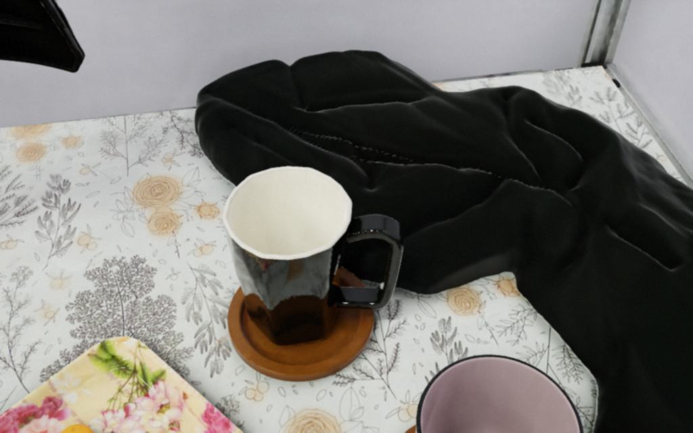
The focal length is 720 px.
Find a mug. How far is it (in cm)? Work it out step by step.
Position in the image: (273, 212)
Opposite edges: (235, 271), (399, 223)
Apparent span = √((399 - 235)² + (271 - 223)²) = 171 px
True span ≈ 11.4 cm
Distance = focal length · true span / apparent span = 720 · 11.4 / 171 = 48.0 cm
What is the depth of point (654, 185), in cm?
58.0
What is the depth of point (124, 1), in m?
0.699
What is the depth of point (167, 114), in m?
0.725
